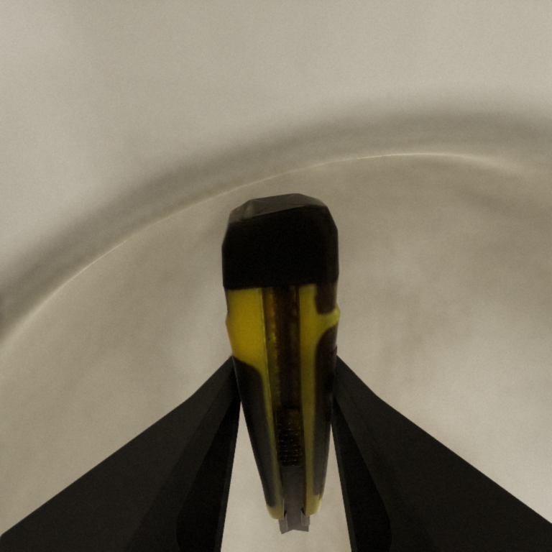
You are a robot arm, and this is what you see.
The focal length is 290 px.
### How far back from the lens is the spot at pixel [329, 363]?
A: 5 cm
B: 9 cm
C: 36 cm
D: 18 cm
B: 9 cm

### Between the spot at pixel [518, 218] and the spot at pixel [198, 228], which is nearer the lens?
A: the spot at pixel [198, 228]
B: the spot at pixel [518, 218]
B: the spot at pixel [518, 218]

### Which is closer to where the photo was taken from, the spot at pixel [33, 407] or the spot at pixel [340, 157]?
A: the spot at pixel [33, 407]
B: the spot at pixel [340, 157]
B: the spot at pixel [340, 157]

